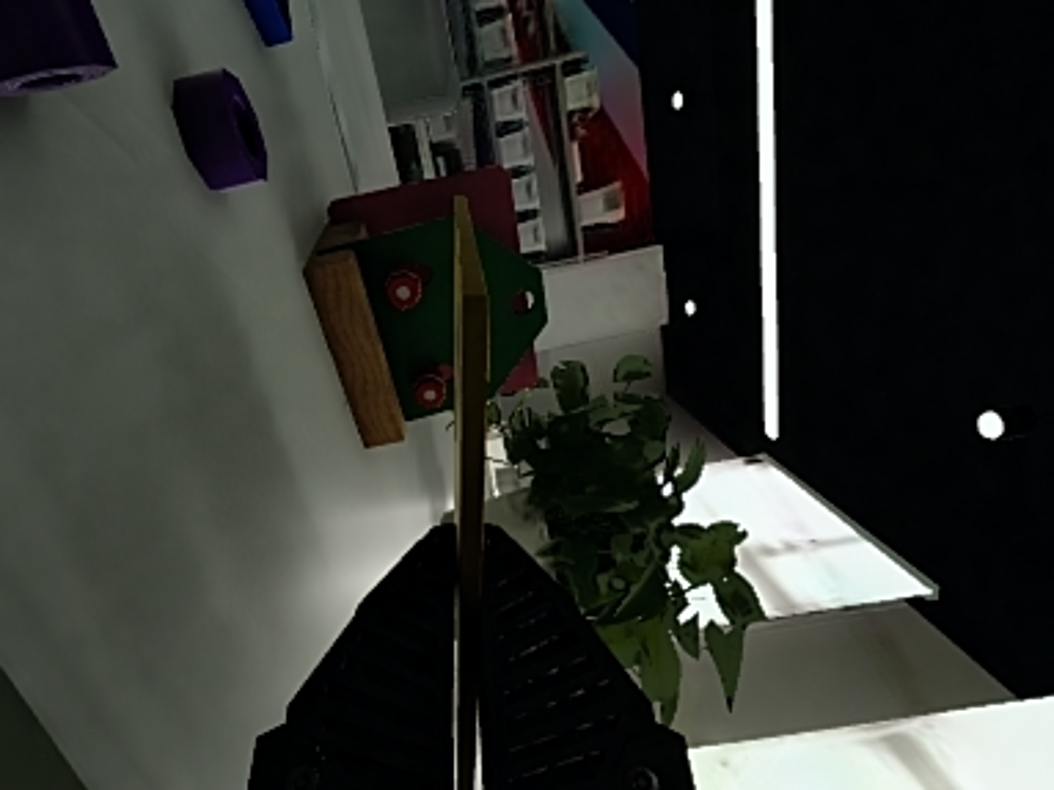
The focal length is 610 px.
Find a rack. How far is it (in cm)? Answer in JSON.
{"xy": [345, 290], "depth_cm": 36.2}
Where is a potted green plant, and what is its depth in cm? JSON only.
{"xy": [593, 494], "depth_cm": 66.4}
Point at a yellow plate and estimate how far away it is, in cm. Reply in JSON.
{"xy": [471, 428], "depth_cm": 9.2}
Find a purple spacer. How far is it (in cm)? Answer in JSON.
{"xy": [37, 39], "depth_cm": 12.2}
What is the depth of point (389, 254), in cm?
37.9
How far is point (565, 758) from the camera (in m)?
0.088
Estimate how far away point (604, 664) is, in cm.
9.8
